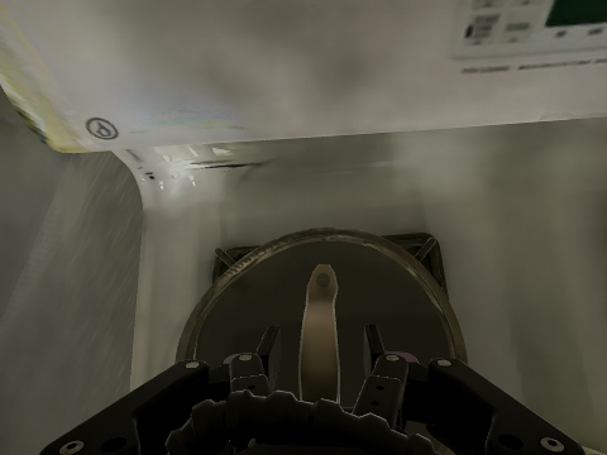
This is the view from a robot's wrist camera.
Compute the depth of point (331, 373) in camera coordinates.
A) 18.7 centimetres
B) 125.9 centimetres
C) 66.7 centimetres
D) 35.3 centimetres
A) 18.7 centimetres
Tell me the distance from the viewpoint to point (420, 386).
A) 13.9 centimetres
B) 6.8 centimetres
A) 13.9 centimetres
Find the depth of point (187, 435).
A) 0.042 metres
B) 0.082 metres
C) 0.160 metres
B) 0.082 metres
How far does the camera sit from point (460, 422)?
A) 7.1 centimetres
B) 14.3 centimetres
B) 14.3 centimetres
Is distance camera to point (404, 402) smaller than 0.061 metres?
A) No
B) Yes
A) No
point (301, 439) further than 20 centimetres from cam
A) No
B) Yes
A) No
